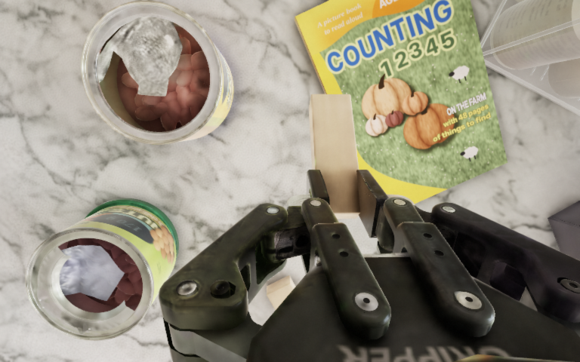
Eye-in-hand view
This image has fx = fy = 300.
Depth-wise, along the approach, the green lid at pixel x=170, y=226 lies in front of the fingers by 7.4 cm.
Compared with the fingertips, the green lid at pixel x=170, y=226 sits off to the side by 13.0 cm left.
Seen from the hand camera, aiming at the green lid at pixel x=170, y=226 calls for a shift down.
